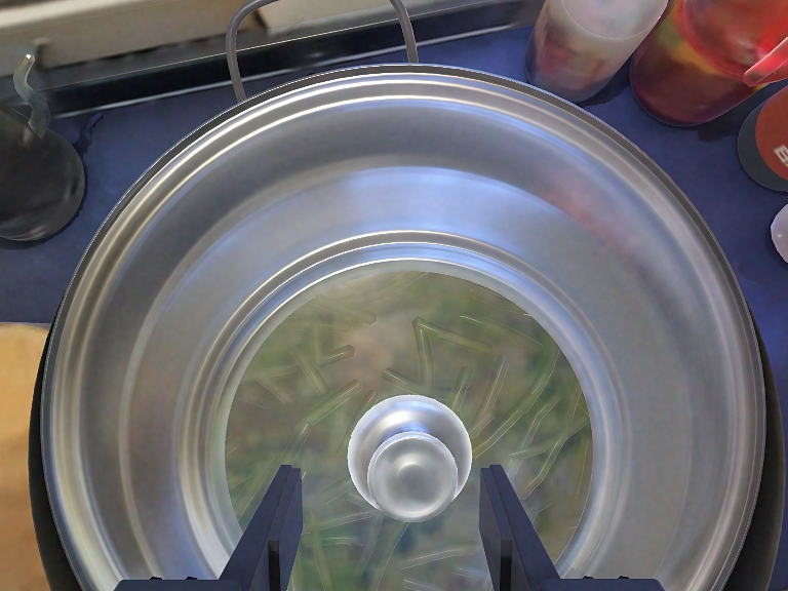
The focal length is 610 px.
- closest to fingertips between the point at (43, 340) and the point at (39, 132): The point at (43, 340).
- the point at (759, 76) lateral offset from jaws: 24 cm to the right.
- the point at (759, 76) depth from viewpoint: 40 cm.
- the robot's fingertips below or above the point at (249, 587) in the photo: Above.
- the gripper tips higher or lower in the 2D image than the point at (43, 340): Lower.
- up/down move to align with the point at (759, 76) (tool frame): 17 cm up.
